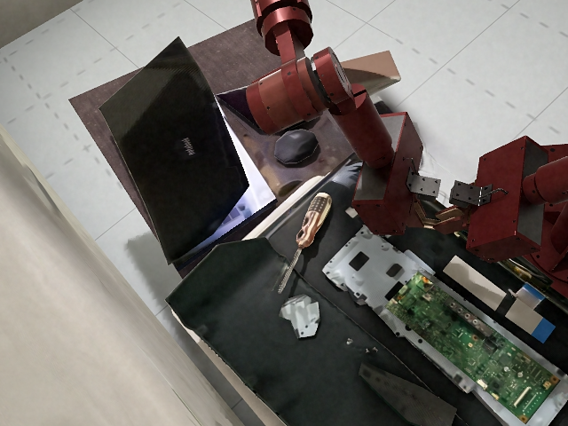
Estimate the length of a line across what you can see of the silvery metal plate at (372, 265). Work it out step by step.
Real span ≈ 10.6 cm
Edge pixels: (426, 357), (470, 302)
Span in the image = √((470 − 426)² + (357 − 302)²) = 70 px
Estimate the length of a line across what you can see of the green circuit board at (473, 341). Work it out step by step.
Real span ≈ 7.4 cm
Edge pixels: (455, 365), (488, 324)
Span in the image = √((488 − 455)² + (365 − 324)²) = 53 px
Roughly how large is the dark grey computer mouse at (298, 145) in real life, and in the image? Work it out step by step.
Real span ≈ 9.6 cm
Edge pixels: (275, 145), (316, 145)
Span in the image = 316 − 275 = 41 px
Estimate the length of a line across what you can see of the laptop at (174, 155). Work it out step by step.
Real span ≈ 24.8 cm
Edge pixels: (133, 180), (229, 123)
Span in the image = √((229 − 133)² + (180 − 123)²) = 112 px
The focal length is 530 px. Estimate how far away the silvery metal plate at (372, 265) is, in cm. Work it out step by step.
Distance = focal length × real span / span in the image = 530 × 10.6 / 70 = 80.3 cm
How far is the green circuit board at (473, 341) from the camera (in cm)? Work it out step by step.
Distance = focal length × real span / span in the image = 530 × 7.4 / 53 = 74.0 cm
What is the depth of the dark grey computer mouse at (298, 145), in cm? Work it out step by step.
Distance = focal length × real span / span in the image = 530 × 9.6 / 41 = 124.1 cm
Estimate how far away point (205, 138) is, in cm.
105.1
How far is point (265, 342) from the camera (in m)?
0.813
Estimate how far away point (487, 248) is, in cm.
63.6
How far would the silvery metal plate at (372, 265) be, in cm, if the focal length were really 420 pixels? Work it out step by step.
Distance = focal length × real span / span in the image = 420 × 10.6 / 70 = 63.6 cm
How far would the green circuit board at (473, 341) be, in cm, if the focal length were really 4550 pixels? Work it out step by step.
Distance = focal length × real span / span in the image = 4550 × 7.4 / 53 = 635.3 cm
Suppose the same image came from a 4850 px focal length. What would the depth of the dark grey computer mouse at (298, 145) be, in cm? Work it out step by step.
Distance = focal length × real span / span in the image = 4850 × 9.6 / 41 = 1135.6 cm
